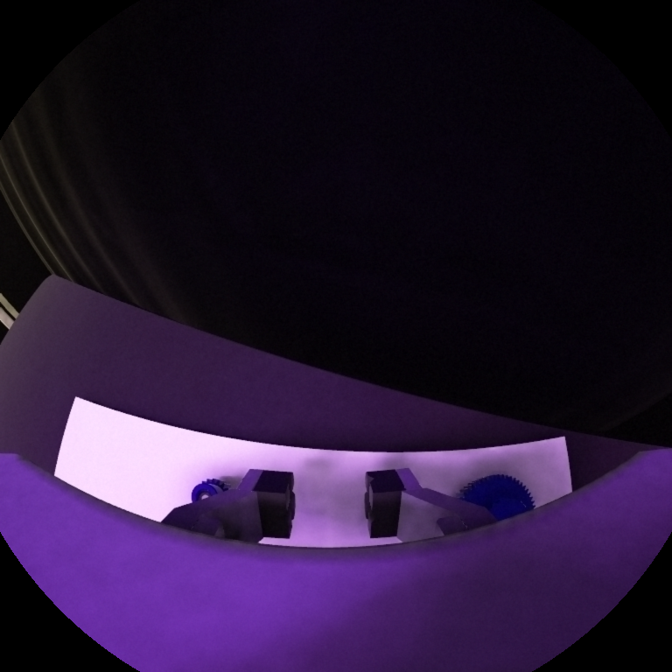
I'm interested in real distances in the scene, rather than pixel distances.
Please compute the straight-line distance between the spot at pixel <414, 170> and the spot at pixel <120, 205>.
0.828m
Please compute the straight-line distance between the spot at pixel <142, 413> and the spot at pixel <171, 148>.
0.568m
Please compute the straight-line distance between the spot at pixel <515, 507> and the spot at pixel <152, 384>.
0.245m
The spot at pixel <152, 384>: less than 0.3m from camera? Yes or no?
yes
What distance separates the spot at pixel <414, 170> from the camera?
0.354m
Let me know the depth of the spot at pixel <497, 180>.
0.318m
